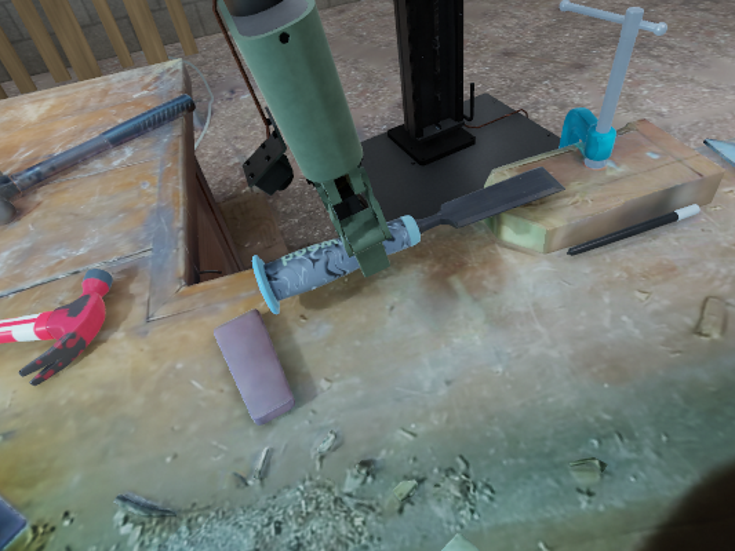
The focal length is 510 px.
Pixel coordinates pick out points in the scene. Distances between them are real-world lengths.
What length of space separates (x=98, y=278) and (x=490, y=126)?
1155 mm

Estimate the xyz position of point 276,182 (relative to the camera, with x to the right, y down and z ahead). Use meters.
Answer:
(-0.060, -0.062, 0.336)

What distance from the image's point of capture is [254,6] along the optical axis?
0.842 ft

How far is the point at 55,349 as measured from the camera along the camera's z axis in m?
0.42

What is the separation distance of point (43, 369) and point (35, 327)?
0.04 m

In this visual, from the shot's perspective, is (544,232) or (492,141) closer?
(544,232)

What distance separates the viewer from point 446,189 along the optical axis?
1215 mm

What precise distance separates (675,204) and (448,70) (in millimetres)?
907

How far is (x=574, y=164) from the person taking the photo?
0.47 m

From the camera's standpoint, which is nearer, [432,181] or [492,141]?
[432,181]

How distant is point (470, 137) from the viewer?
4.355 ft

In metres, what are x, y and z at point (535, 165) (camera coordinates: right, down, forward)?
(0.158, -0.103, 0.475)

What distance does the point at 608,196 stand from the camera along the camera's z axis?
0.43 meters

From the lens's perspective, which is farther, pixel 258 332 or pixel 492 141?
pixel 492 141

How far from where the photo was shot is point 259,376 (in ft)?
1.25

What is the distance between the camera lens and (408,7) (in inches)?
41.57

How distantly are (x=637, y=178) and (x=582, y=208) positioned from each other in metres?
0.06
